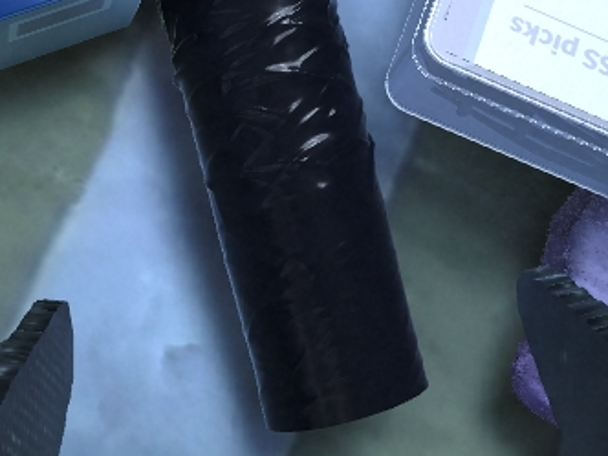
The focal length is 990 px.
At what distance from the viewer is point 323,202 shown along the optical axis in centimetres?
20.8

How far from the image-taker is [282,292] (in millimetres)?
209

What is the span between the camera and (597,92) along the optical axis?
0.713ft

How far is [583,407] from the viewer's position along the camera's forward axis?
0.108 m

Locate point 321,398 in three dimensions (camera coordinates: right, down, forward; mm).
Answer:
(4, 36, 210)

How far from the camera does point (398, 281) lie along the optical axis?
22.0 centimetres

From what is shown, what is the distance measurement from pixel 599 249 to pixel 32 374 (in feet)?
0.557

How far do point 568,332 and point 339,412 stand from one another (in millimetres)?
106

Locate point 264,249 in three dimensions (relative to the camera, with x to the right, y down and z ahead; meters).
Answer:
(-0.008, 0.005, 0.208)

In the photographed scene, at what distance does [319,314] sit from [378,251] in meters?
0.019

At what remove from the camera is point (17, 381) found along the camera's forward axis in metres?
0.096

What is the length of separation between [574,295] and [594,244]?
134mm

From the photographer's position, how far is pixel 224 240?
0.705ft

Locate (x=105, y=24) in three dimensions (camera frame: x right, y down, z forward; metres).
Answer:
(-0.043, -0.044, 0.212)

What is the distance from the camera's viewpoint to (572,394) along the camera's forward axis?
4.37 inches

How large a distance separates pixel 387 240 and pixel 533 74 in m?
0.047

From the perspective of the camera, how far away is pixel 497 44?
0.215 metres

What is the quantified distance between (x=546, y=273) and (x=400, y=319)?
3.71 inches
